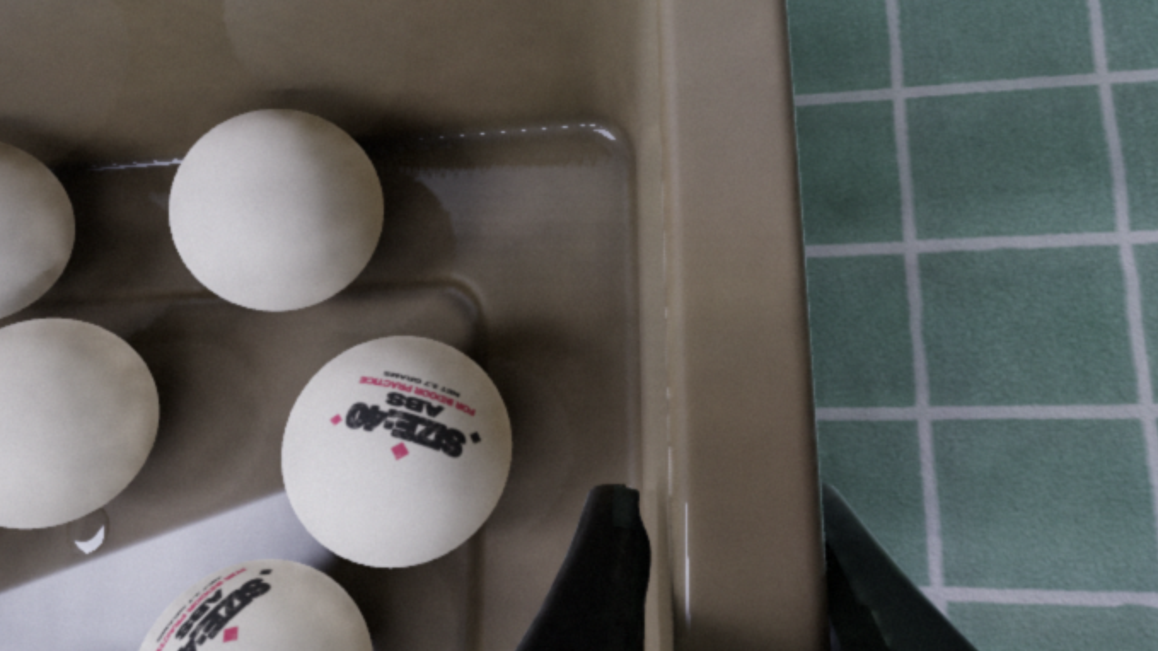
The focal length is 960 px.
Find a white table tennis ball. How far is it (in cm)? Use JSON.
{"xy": [277, 237], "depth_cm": 17.4}
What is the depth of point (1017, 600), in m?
0.211
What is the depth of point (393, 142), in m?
0.214
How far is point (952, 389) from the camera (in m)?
0.224
